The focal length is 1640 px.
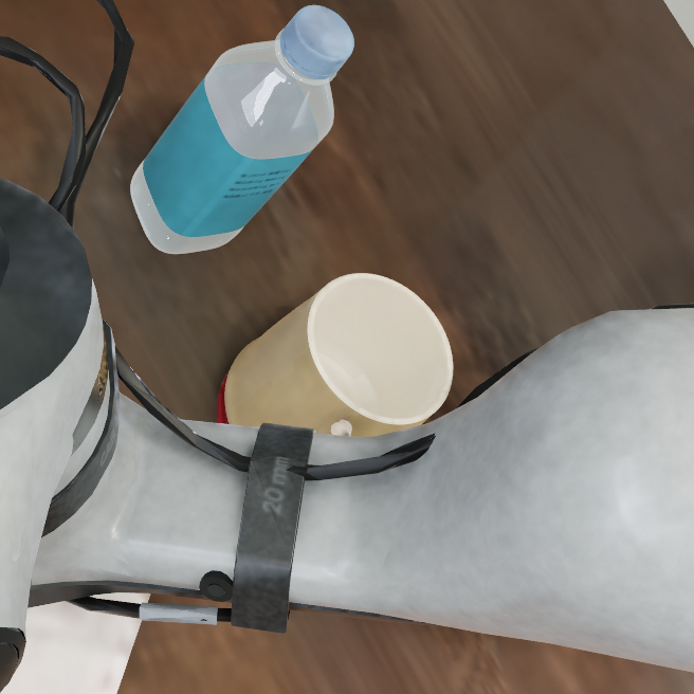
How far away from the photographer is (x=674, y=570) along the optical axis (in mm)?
452

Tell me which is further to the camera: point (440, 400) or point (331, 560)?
point (440, 400)

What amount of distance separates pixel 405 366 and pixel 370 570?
11.48 inches

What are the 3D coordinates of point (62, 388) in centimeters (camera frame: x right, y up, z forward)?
(-8.2, -1.2, 47.7)

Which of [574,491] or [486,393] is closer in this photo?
[574,491]

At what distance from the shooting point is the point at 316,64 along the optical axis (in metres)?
0.730

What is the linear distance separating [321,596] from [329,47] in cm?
27.9

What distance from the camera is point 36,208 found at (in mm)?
490

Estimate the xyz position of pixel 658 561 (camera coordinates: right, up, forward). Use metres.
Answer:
(0.086, -0.059, 0.452)

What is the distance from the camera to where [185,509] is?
567mm

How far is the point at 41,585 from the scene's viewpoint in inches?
22.46

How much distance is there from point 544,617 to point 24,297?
0.178 m

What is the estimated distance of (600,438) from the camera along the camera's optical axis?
460 mm

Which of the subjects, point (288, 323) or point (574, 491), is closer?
point (574, 491)

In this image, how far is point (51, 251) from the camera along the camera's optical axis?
47.9 centimetres

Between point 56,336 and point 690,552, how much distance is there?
18.8 centimetres

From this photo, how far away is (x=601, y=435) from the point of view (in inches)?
18.12
